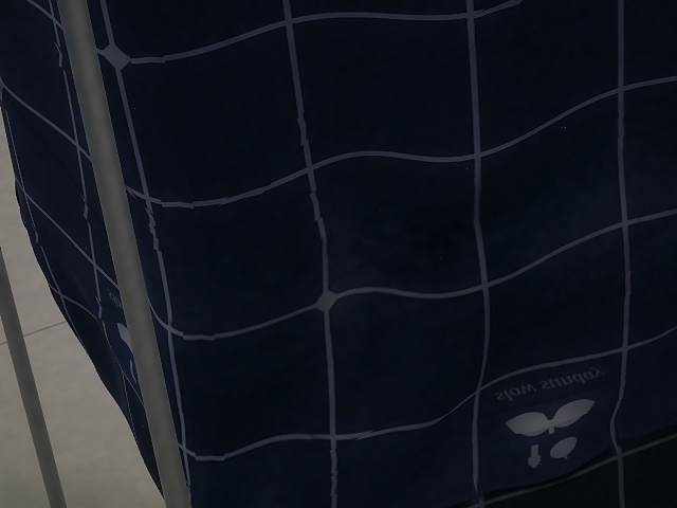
The distance between the lens and point (174,341) is 2.2 metres.
Comparing point (83,170) and point (281,158), the smaller distance from the camera belongs to point (281,158).
Relative to the camera, point (584,200) sits at a depth of 2.2 metres.
In camera coordinates, point (354,334) has a depth of 2.3 metres.
Measured from the camera, point (593,492) is 2.5 metres away.
